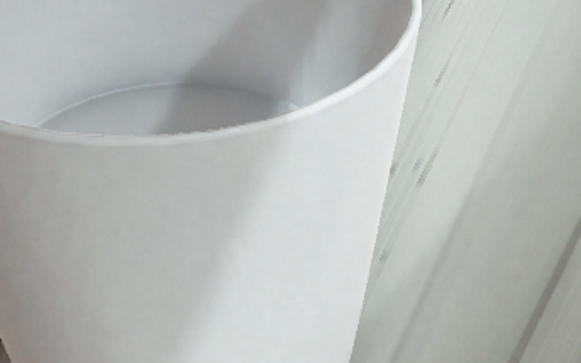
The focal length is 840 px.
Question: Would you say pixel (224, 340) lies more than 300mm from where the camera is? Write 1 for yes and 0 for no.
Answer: 0

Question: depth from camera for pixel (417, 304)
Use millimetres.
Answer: 202mm

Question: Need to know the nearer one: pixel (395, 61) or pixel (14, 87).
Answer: pixel (395, 61)

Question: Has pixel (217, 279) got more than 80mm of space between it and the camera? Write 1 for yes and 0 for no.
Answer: 1

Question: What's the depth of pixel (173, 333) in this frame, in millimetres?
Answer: 151mm

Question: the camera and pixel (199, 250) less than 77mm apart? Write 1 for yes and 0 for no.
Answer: 0

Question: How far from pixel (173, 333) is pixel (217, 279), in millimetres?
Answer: 16mm

